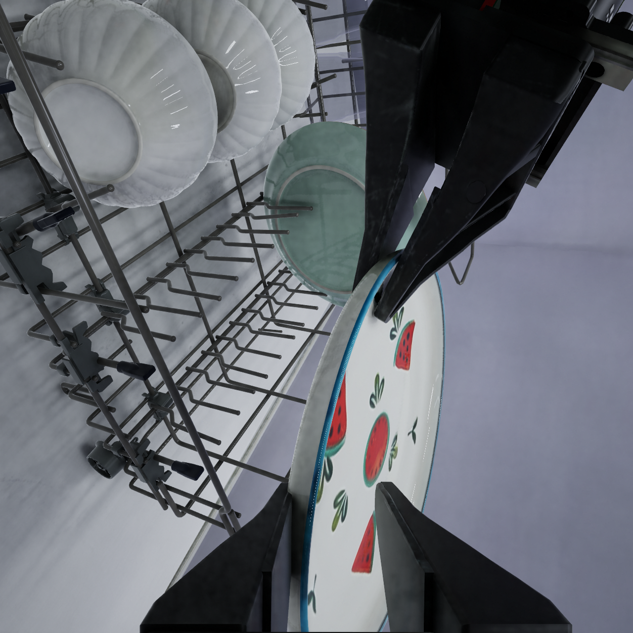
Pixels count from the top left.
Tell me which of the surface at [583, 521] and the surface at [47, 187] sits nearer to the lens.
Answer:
The surface at [47, 187].
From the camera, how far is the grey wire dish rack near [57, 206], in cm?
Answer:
28.8 centimeters.
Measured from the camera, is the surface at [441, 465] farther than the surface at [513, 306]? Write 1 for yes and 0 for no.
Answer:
0
